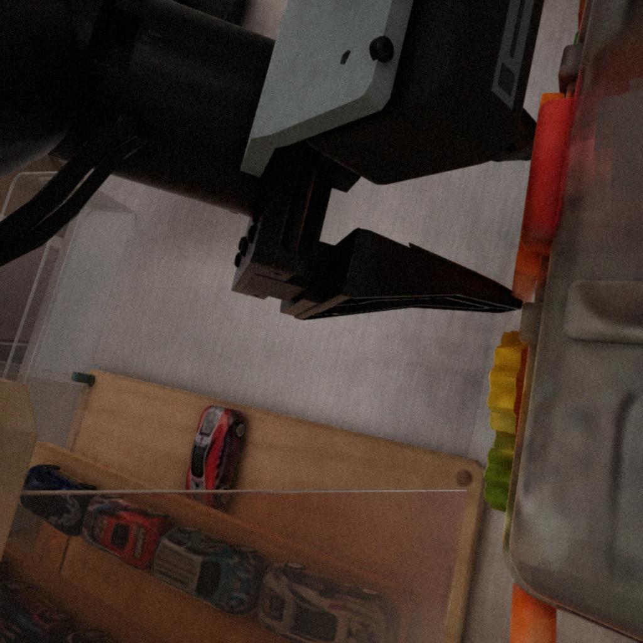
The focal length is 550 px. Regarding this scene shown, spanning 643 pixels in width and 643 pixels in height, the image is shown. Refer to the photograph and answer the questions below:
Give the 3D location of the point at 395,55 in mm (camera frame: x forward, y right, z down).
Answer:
(100, 13, -49)

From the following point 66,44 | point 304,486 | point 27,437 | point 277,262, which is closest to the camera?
point 27,437

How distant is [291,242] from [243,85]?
0.154ft

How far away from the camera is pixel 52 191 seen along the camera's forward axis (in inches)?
5.40

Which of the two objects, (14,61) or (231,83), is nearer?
(14,61)

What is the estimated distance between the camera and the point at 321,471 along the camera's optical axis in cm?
31.2

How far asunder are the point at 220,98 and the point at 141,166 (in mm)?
33

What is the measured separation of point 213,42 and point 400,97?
3.26 inches

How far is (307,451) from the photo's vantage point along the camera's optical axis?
1.051ft

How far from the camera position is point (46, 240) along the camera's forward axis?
5.44 inches

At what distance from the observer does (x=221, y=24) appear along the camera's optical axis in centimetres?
16.4

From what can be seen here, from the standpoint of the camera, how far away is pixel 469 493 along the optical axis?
26.7 cm

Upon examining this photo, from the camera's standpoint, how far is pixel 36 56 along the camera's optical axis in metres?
0.110

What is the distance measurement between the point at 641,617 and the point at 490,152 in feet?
0.341

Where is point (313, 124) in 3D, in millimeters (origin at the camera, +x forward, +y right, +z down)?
(111, -2, -40)

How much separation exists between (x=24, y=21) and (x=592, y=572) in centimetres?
16.7

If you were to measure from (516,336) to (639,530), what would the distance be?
0.247 ft

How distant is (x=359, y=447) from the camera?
30.4 centimetres

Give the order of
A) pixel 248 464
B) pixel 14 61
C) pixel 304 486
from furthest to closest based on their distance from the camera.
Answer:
pixel 248 464
pixel 304 486
pixel 14 61

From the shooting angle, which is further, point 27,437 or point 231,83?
point 231,83

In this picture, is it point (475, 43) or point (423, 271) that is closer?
point (475, 43)

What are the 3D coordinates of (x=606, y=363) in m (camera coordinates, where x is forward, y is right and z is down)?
(0.135, 0.070, 0.010)

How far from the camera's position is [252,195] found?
6.81 inches
